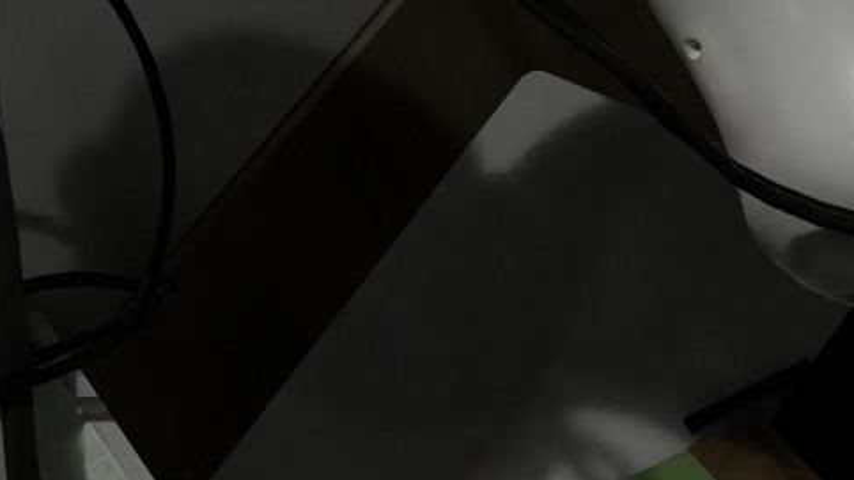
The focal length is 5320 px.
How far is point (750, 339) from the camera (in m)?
2.23
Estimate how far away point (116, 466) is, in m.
1.99
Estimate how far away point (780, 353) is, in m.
2.22
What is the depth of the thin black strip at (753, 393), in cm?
219.7
